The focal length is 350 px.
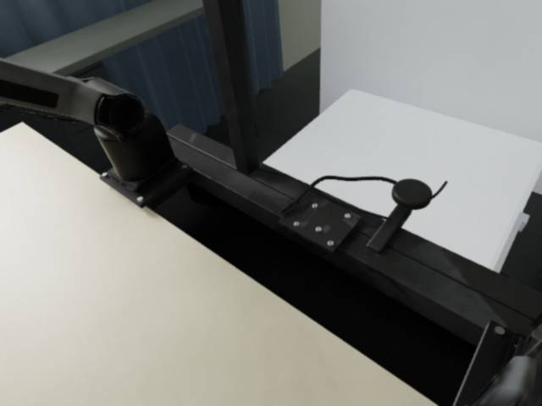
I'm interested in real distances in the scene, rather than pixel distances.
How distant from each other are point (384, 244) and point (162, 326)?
0.31m

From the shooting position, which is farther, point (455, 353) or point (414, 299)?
point (455, 353)

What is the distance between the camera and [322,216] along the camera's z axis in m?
0.52

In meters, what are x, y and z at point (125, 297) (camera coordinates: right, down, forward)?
(-0.191, 0.124, 0.463)

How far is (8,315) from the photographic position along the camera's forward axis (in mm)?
459

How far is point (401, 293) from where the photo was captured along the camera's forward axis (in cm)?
45.2

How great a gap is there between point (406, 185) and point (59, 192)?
58.2 cm

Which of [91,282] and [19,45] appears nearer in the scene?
[91,282]

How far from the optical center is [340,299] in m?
0.56

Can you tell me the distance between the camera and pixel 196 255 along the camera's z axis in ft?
1.64

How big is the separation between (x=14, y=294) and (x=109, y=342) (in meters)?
0.17

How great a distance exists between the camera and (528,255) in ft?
4.29

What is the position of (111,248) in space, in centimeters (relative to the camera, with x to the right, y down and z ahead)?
(-23.8, 6.8, 52.4)

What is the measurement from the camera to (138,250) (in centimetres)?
51.6

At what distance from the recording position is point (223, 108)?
6.819ft

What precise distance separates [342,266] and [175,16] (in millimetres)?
1167

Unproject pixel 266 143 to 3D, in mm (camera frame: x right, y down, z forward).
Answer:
(-25, -327, 1924)

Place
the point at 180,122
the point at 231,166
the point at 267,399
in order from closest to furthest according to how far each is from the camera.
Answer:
the point at 267,399
the point at 231,166
the point at 180,122

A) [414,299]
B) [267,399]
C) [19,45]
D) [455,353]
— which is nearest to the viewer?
[267,399]

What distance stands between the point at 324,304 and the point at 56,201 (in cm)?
48.6

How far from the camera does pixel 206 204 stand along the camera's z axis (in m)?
0.73

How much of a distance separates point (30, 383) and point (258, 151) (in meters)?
1.57
